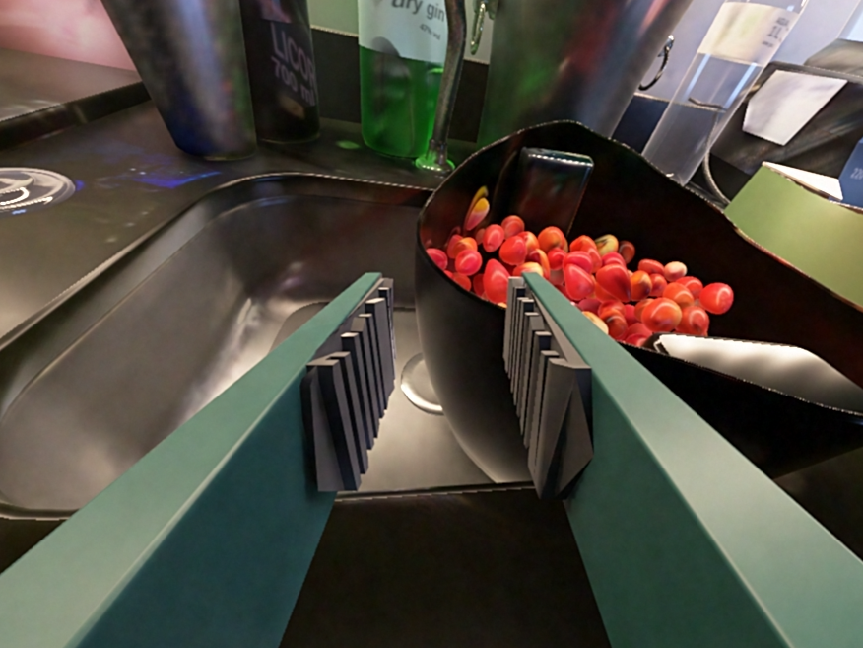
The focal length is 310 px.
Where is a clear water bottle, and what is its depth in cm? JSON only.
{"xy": [683, 130], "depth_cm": 44.5}
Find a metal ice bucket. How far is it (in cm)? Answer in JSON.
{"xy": [564, 19], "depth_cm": 27.8}
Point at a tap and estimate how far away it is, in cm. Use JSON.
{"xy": [431, 163], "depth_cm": 37.9}
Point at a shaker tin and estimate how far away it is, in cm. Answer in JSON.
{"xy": [187, 34], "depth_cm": 24.0}
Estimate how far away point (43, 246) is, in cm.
18.6
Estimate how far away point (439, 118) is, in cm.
34.9
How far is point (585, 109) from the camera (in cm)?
32.6
